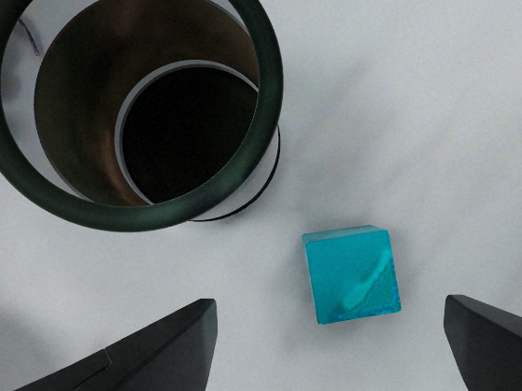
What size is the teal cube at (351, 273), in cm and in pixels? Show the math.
Actual size ≈ 4.6 cm
Endpoints: (344, 227), (359, 318)
Size in the image = sqrt((359 - 344)^2 + (318 - 227)^2) = 92 px
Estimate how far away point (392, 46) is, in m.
0.225
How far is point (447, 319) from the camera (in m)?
0.106
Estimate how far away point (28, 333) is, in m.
0.209
